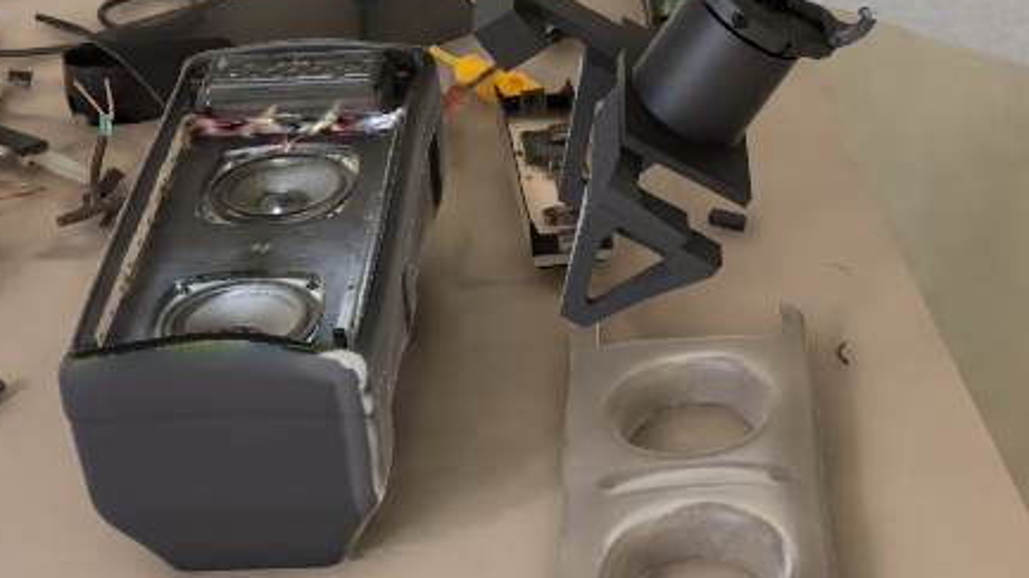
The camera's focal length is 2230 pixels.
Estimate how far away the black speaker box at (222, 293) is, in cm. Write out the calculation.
True span ≈ 15.6 cm
Edge pixels: (97, 269), (411, 330)
Span in pixels = sqrt((411 - 97)^2 + (330 - 269)^2) = 320 px
Depth = focal length * true span / span in pixels = 2230 * 15.6 / 320 = 108.7 cm
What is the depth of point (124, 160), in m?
1.387
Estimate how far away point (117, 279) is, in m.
1.049
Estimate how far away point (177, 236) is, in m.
1.103
